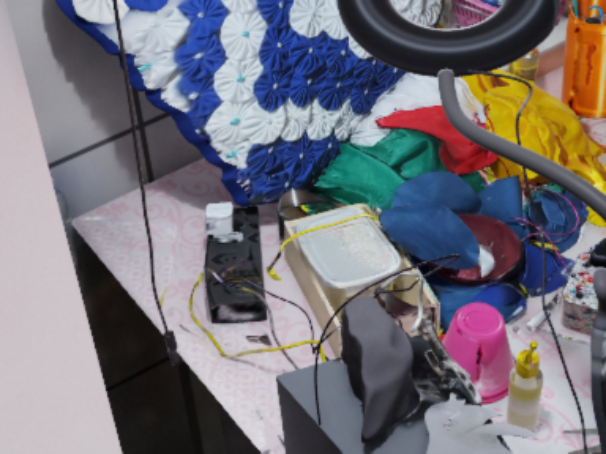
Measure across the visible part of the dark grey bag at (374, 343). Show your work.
Actual size ≈ 11.6 cm
Opposite edges: (363, 296), (393, 423)
Apparent size = √((393 − 363)² + (423 − 296)²) = 130 px
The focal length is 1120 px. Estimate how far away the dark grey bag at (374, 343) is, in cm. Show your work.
Depth = focal length × actual size / apparent size = 1120 × 11.6 / 130 = 99.9 cm
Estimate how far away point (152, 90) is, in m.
1.31
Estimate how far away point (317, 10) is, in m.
1.33
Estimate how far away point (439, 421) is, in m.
0.99
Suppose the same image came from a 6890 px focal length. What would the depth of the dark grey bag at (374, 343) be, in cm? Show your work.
Depth = focal length × actual size / apparent size = 6890 × 11.6 / 130 = 614.8 cm
